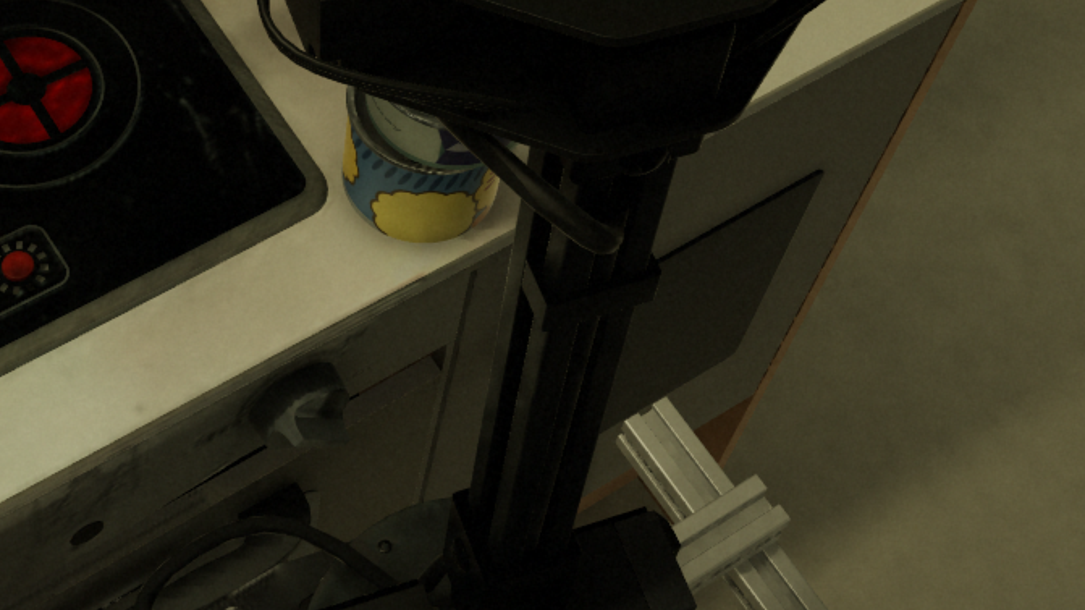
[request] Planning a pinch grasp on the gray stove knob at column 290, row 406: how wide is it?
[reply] roughly 2.8 cm
